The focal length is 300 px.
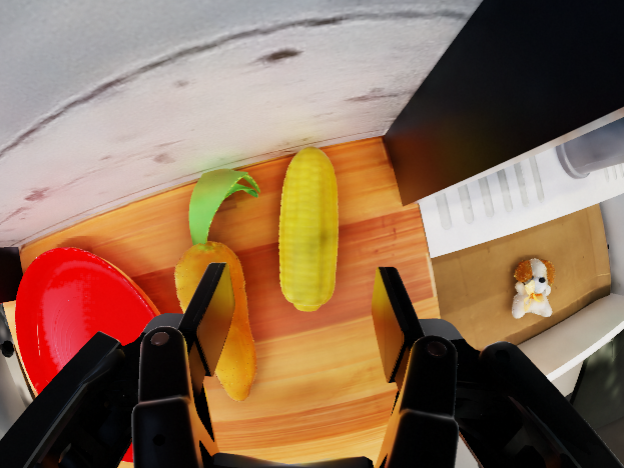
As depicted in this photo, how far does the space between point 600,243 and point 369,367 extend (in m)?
0.37

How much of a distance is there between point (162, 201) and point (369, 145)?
0.457 ft

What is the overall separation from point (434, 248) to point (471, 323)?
6.02 inches

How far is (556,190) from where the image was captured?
0.18 meters

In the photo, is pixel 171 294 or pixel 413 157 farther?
pixel 171 294

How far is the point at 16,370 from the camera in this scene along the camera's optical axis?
2.530ft

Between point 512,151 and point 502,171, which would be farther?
point 502,171

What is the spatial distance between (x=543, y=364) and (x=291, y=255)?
0.28m

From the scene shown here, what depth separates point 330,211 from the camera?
0.15 metres

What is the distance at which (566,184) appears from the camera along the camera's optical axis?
181mm

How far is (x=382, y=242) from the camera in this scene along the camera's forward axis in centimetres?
18.1

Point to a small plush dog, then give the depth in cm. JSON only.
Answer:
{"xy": [534, 278], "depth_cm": 24.8}

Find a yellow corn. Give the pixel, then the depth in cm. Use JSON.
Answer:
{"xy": [314, 259], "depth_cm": 15.0}

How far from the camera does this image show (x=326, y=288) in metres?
0.15

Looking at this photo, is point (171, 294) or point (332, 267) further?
point (171, 294)

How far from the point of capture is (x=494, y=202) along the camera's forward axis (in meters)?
0.18

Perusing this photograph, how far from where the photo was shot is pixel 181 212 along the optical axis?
7.08 inches

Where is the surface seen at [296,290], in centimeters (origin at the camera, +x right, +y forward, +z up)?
(-0.8, 15.1, -2.9)

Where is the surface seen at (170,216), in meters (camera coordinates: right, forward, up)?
(-0.092, 0.180, 0.012)
